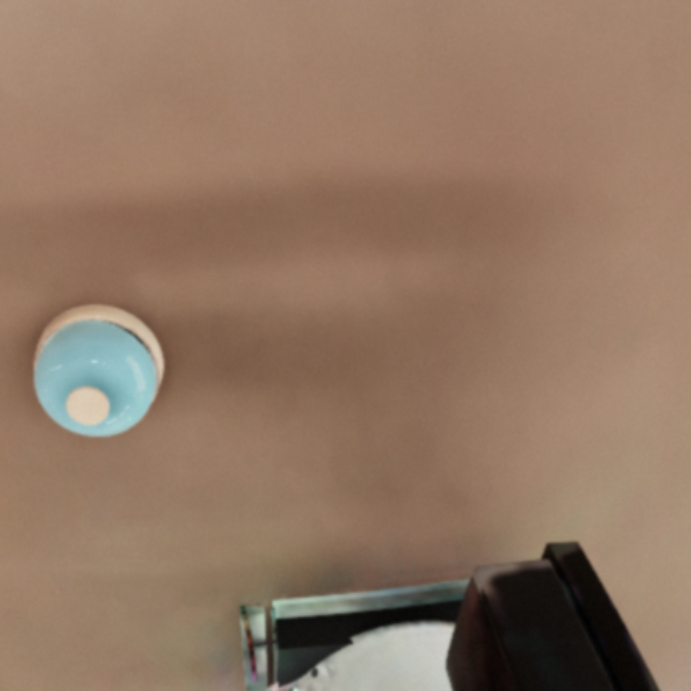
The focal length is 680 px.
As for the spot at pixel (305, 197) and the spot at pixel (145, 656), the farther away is the spot at pixel (145, 656).
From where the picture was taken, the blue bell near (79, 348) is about 29.0 cm away.
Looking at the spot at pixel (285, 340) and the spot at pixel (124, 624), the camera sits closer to the spot at pixel (285, 340).
